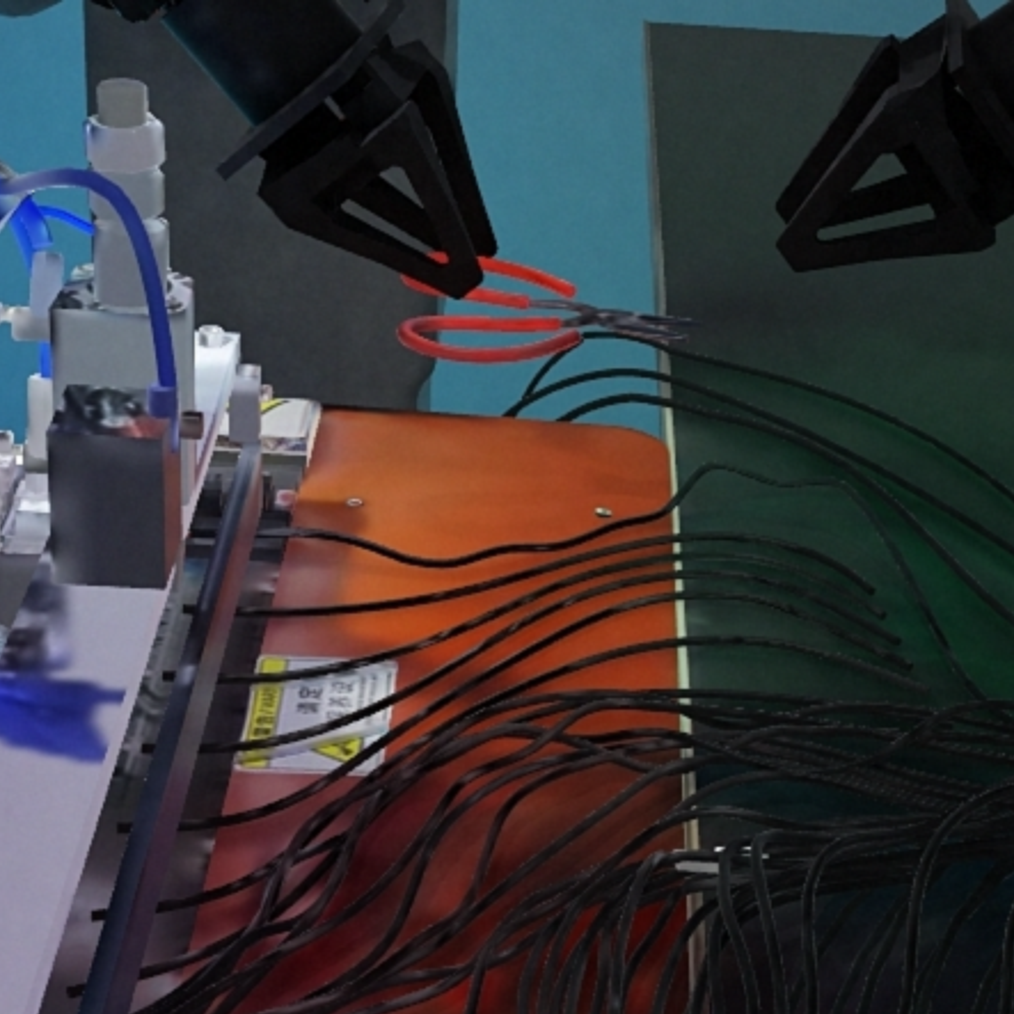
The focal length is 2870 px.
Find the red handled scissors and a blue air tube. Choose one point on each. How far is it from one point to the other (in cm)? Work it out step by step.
Red handled scissors: at (600, 319), depth ≈ 112.0 cm
Blue air tube: at (156, 305), depth ≈ 87.0 cm
Difference across the image ≈ 13.1 cm
Depth difference = 112.0 − 87.0 = 25.0 cm
Distance = √(difference across the image² + depth difference²) = √(13.1² + 25.0²) = 28.2 cm
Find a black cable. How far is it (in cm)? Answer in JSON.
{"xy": [964, 575], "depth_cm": 111.5}
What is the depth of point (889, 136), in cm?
104.3
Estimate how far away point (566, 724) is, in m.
0.962
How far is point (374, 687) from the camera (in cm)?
101.2
